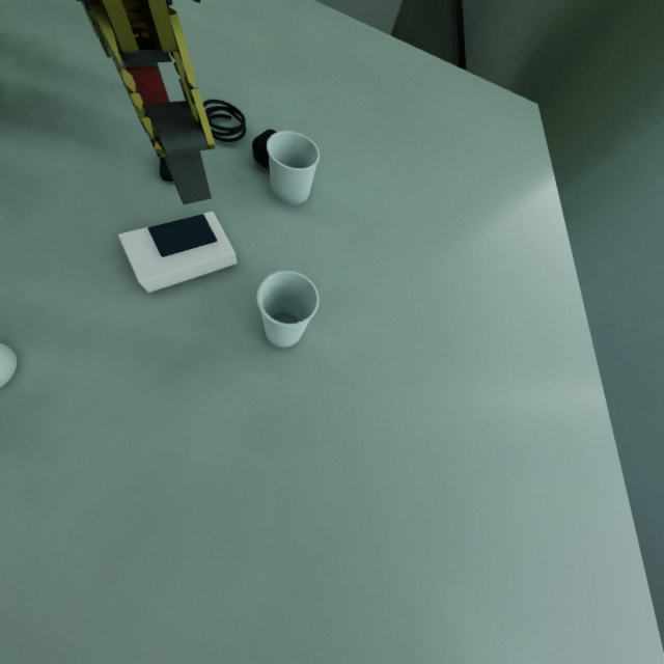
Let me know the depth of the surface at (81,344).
About 25.6 cm.
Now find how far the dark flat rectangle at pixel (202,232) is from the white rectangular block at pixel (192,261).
They're about 3.8 cm apart.
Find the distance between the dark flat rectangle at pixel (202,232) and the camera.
It's 29.4 cm away.
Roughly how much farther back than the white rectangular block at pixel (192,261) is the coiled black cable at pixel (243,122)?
By about 9.0 cm.
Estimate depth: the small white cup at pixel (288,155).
I'd say 36.0 cm.
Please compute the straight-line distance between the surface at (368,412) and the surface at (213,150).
Around 43.5 cm.
